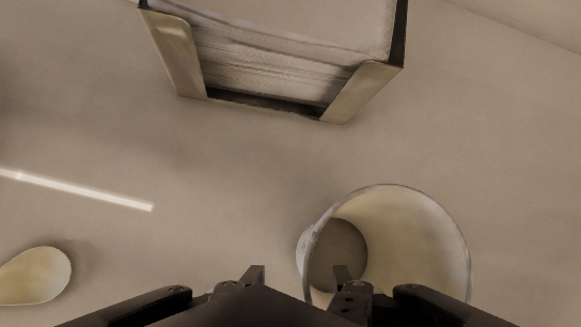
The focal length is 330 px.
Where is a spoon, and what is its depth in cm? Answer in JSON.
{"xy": [34, 274], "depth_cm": 22.2}
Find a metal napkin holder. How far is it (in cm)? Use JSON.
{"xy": [361, 82], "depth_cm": 20.7}
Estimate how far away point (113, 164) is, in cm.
24.5
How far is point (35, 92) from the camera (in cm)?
24.2
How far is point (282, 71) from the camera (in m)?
0.221
